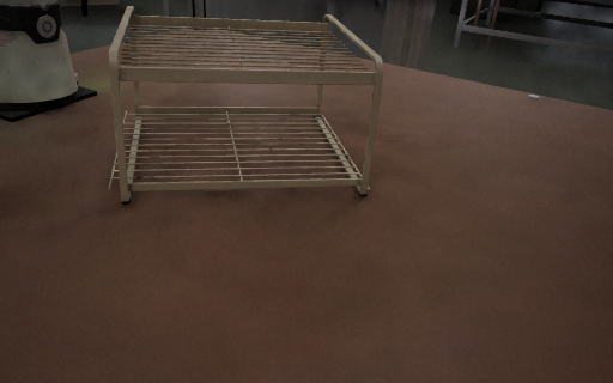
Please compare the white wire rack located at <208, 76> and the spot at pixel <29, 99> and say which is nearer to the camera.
white wire rack located at <208, 76>
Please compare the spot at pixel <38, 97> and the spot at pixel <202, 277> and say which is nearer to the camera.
spot at pixel <202, 277>
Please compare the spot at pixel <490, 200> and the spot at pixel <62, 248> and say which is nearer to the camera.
spot at pixel <62, 248>
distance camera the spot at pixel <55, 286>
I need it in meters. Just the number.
0.504
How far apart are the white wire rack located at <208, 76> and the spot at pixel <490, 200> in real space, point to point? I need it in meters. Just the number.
0.388
